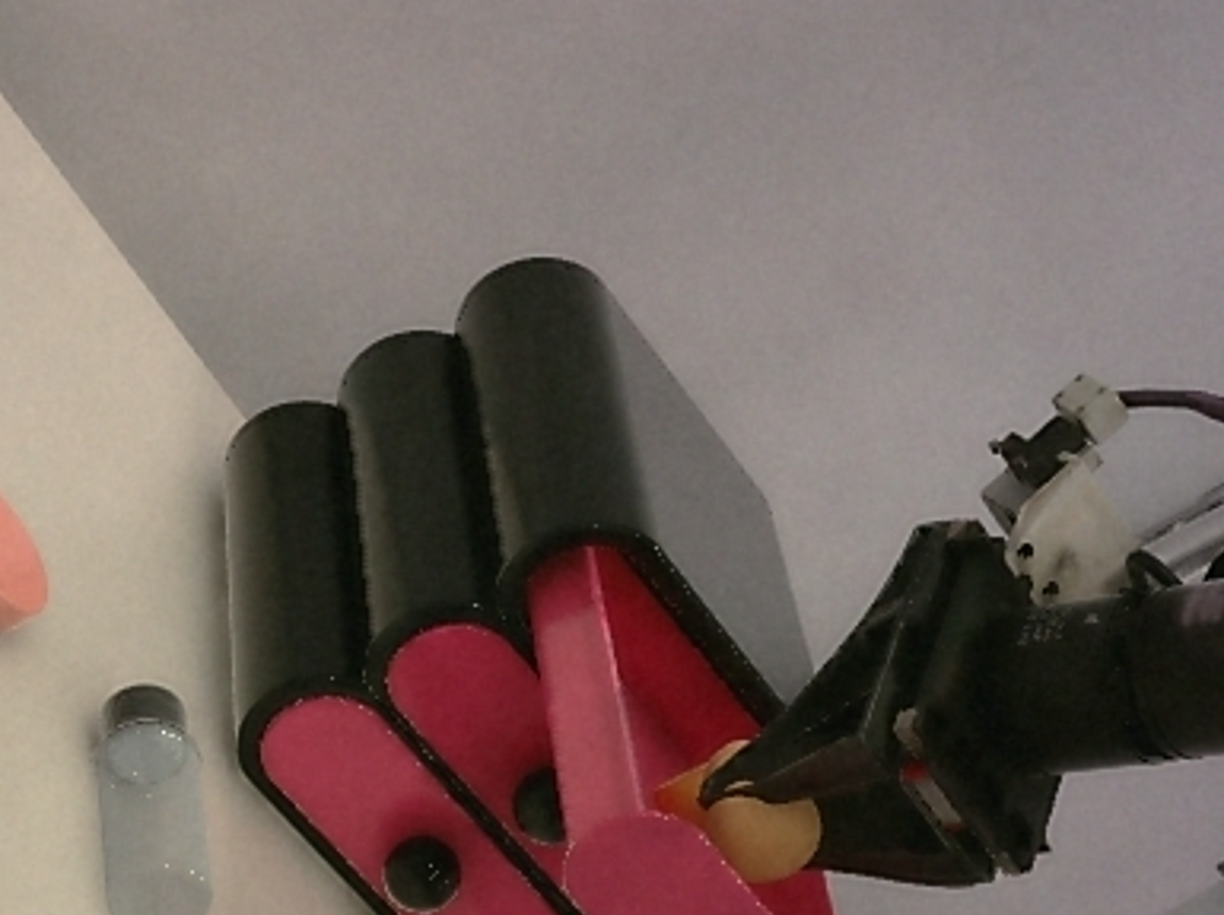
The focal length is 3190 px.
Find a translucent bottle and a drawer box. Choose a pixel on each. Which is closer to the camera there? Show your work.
Translucent bottle: at (173, 878), depth: about 106.4 cm
Drawer box: at (465, 656), depth: about 119.6 cm
Compare the depths: 106.4 < 119.6
Answer: translucent bottle
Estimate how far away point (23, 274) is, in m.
1.306
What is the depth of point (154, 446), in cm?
133.7
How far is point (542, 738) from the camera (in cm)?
122.3
